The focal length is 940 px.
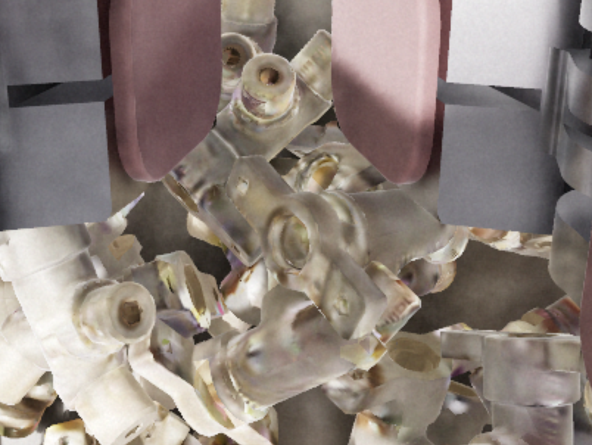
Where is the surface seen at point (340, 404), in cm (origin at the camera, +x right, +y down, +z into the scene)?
(0.7, 3.0, 15.8)

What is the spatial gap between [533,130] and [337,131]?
6.7cm

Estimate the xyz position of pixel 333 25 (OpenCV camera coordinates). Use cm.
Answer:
(0.5, -2.8, 13.3)

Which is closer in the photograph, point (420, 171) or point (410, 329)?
point (420, 171)

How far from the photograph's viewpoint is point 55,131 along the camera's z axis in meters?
0.107

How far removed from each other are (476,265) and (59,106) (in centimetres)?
11.4

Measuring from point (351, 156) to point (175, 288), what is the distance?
0.038m

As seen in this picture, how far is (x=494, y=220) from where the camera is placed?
4.40 inches

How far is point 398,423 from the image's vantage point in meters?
0.166

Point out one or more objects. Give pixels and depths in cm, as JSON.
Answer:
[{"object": "valve", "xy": [84, 336], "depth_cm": 14.2}]

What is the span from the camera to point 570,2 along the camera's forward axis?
0.326 feet

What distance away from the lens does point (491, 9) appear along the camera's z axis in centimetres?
10.1

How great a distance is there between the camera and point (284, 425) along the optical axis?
7.72 inches

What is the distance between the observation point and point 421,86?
108 millimetres

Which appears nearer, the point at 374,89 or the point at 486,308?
the point at 374,89

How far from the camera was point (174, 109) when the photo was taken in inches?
4.77
